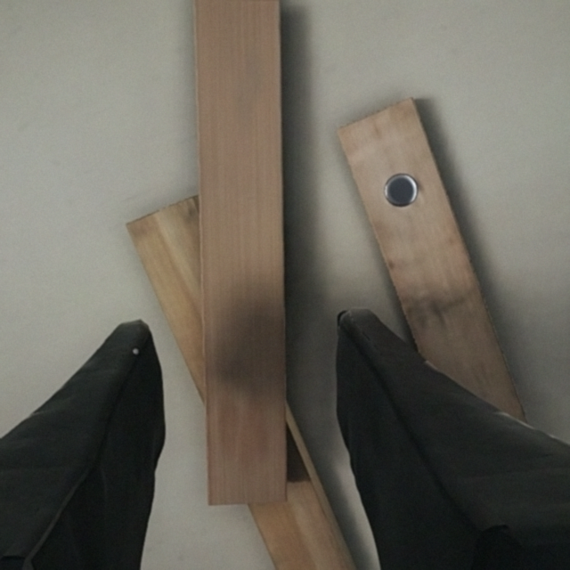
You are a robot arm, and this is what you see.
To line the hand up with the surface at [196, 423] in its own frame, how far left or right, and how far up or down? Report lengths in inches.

Shift 0.5 inches to the left and 1.5 inches down.

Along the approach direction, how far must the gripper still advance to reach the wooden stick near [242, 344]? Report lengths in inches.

0.6 inches forward.

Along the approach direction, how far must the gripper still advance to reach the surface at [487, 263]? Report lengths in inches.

0.9 inches forward.

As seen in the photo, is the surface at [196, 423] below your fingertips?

Yep.

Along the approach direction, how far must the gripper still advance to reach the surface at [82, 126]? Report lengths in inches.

2.0 inches forward.

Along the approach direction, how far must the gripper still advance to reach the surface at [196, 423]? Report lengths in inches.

1.0 inches forward.

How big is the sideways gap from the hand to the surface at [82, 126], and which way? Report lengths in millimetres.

Close to 36 millimetres to the left.

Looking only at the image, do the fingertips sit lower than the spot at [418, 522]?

Nope.

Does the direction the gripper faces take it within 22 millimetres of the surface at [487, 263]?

nope

